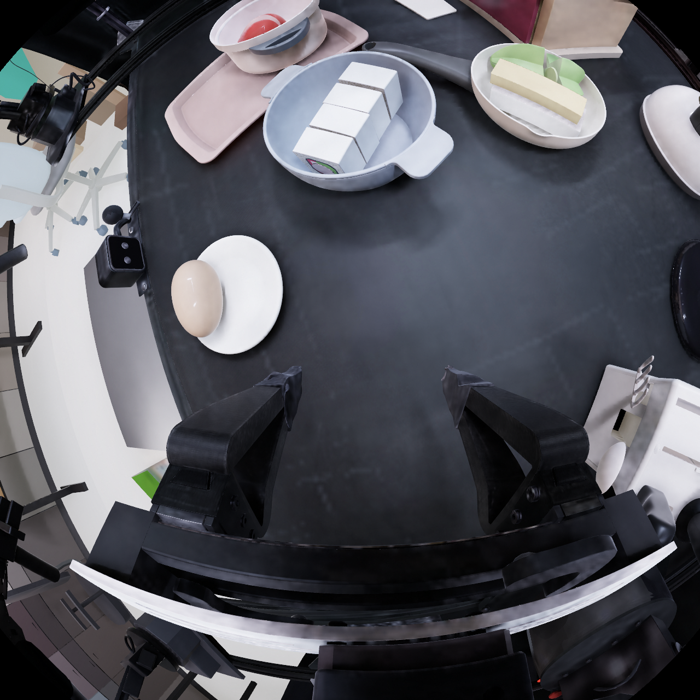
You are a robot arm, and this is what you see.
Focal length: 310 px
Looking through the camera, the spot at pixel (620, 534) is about 1.9 inches away.
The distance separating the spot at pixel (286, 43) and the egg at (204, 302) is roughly 9.3 inches.
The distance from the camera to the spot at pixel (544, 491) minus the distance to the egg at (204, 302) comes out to -5.8 inches.
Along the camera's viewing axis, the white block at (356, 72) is 6.1 inches out.
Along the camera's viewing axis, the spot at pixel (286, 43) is 6.5 inches out.
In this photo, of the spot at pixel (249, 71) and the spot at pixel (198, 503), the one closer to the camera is the spot at pixel (198, 503).
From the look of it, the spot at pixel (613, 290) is 6.9 inches from the camera.
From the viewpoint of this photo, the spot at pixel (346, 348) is 9.0 inches away.
